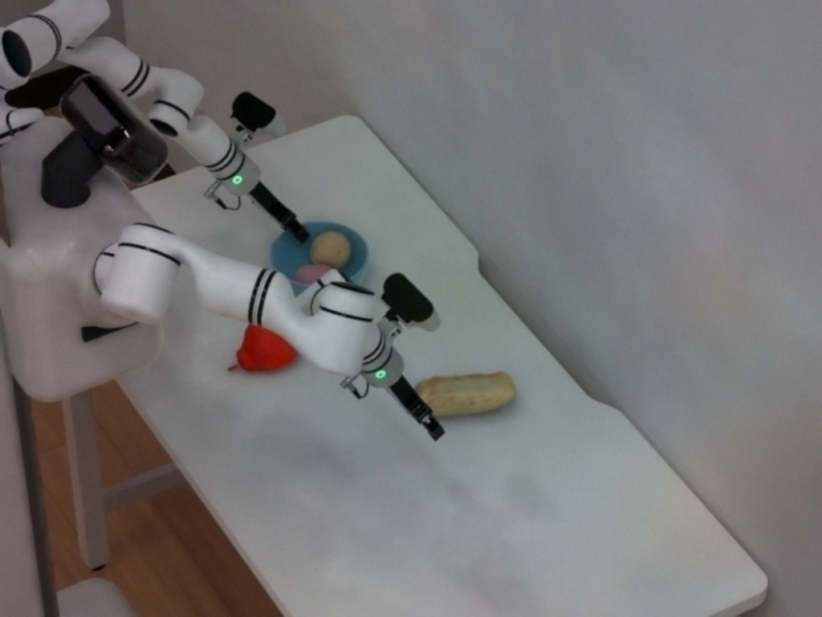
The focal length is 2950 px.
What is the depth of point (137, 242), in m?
3.591
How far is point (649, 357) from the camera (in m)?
4.150
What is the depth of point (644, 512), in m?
4.147
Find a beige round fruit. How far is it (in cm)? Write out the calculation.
Pixel: (333, 243)
Edge pixels: (311, 245), (350, 254)
Apparent size = √((350 − 311)² + (254 − 245)²) = 40 px
True size ≈ 6.1 cm
Distance = focal length × true size ÷ apparent size = 2950 × 6.1 ÷ 40 = 449.9 cm
